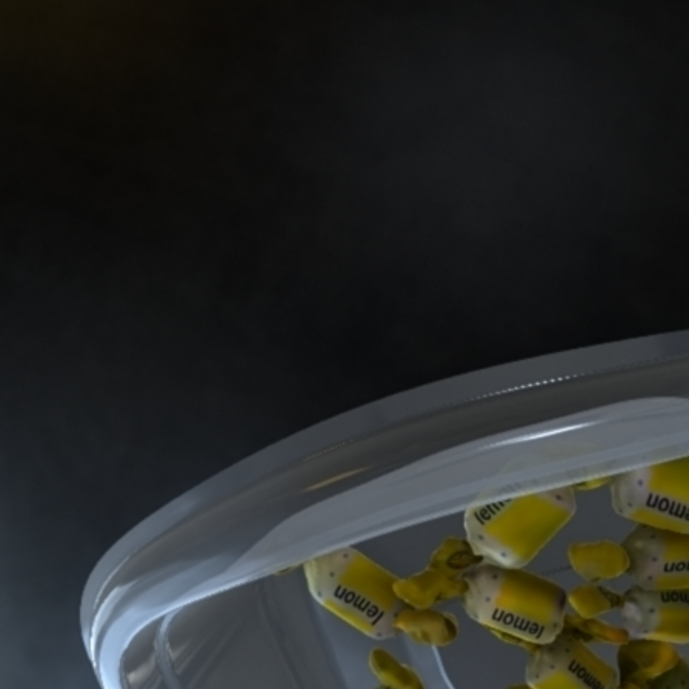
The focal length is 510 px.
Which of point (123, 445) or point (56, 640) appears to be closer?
point (123, 445)

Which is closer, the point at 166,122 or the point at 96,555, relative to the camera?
the point at 166,122

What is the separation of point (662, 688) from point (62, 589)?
199 mm

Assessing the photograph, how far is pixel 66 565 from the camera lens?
0.150 m

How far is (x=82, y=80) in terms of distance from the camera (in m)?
0.120

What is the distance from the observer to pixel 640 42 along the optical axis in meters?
0.086

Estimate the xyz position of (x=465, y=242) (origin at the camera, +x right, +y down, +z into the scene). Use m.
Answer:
(0.025, -0.022, 0.103)

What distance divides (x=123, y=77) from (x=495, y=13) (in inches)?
3.73

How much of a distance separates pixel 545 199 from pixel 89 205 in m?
0.114

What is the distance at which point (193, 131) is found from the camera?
11.4 cm

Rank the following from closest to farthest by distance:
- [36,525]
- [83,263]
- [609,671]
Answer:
[609,671] → [83,263] → [36,525]

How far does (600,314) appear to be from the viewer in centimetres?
9.8

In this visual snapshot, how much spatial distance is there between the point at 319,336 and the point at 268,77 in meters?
0.063

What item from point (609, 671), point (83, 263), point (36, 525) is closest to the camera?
point (609, 671)

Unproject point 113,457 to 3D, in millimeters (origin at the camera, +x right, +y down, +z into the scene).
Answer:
(-68, 31, 135)

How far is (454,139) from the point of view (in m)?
0.100

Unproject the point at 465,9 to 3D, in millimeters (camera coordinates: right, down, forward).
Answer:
(25, -76, 95)

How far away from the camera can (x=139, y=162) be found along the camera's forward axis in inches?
4.67

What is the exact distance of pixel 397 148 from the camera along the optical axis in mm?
103

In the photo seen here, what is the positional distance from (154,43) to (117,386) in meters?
0.093

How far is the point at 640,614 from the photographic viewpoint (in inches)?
3.50

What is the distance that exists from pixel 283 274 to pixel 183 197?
33mm
